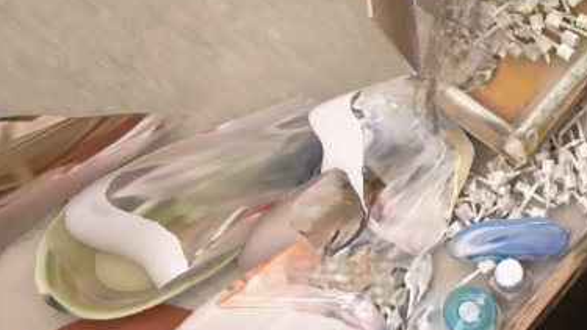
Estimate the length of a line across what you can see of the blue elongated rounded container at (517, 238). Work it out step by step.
Real size ≈ 17.9 cm
Endpoints: (447, 242), (569, 236)
Size in the image = √((569 - 447)² + (242 - 236)²) = 122 px
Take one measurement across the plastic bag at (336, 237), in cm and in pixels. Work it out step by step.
Real size ≈ 25.2 cm
Endpoints: (280, 203), (423, 292)
Size in the image = √((423 - 280)² + (292 - 203)²) = 168 px
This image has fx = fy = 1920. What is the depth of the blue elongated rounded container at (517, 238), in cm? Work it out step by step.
Distance = focal length · real size / size in the image = 1920 · 17.9 / 122 = 281.7 cm
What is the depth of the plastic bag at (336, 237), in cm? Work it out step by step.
Distance = focal length · real size / size in the image = 1920 · 25.2 / 168 = 288.0 cm
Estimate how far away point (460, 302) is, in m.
2.745
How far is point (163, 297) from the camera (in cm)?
287.3
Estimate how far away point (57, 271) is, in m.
2.925
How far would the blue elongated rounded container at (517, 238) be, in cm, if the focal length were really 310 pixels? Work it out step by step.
Distance = focal length · real size / size in the image = 310 · 17.9 / 122 = 45.5 cm
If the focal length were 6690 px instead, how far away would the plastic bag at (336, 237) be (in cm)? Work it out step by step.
Distance = focal length · real size / size in the image = 6690 · 25.2 / 168 = 1003.5 cm
